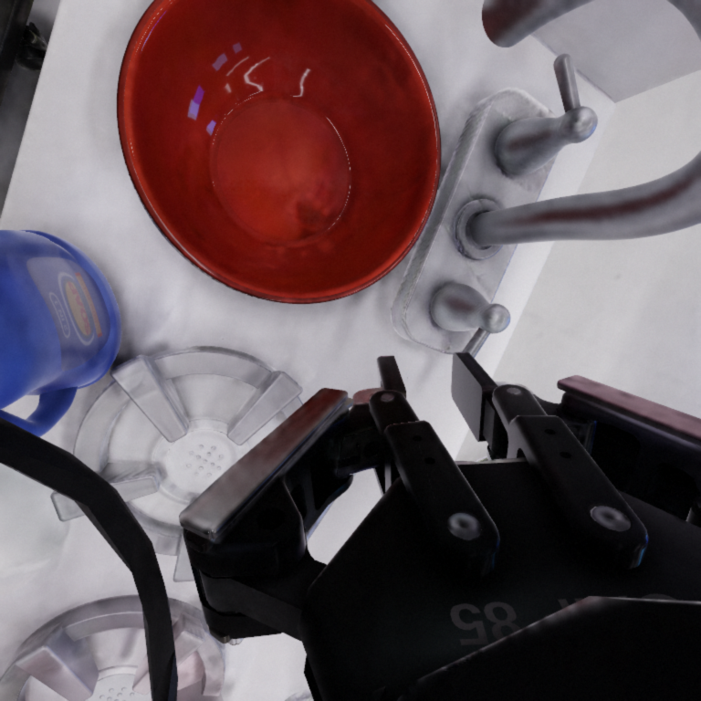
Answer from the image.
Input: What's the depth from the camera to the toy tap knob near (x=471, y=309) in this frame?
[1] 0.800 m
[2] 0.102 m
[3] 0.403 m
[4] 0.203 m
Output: [4] 0.203 m
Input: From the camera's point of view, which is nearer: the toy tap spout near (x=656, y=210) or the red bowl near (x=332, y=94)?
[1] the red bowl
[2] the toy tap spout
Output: [2] the toy tap spout
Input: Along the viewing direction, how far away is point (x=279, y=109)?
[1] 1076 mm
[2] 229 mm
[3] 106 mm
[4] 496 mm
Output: [2] 229 mm
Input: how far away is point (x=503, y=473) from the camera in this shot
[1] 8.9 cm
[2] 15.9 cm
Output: [1] 8.9 cm
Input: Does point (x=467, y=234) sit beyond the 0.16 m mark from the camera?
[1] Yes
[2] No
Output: [1] Yes
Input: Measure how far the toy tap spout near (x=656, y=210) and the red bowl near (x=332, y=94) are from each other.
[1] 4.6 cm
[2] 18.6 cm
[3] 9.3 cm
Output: [2] 18.6 cm
